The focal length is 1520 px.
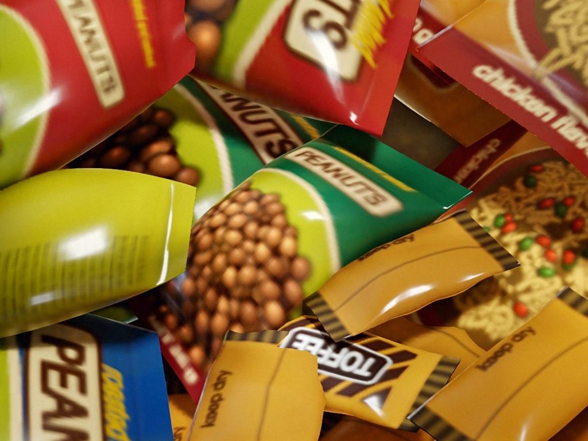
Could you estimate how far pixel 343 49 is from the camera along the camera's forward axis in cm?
36.3

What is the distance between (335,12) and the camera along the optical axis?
1.201 ft

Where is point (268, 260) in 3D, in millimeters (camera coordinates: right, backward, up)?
(-6, -348, -9)

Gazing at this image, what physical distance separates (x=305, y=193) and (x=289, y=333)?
0.107 feet

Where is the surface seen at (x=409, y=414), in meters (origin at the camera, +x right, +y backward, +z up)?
(0.025, -0.327, -0.042)

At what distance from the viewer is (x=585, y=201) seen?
37.3cm

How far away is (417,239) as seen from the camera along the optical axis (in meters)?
0.356

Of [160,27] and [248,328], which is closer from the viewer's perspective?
[248,328]

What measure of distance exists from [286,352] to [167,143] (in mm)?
75

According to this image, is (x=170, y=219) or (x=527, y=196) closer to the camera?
(x=170, y=219)

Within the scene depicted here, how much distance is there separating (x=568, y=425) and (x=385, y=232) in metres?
0.061

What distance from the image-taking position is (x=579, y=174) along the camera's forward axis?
381mm

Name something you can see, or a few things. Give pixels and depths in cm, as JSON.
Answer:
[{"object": "snack packet", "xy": [109, 236], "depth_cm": 33.4}]

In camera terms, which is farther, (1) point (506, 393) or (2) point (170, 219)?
(2) point (170, 219)

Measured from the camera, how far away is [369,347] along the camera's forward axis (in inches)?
13.39

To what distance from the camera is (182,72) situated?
36.7cm

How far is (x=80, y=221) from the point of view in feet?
1.096

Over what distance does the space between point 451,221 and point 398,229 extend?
0.014 metres
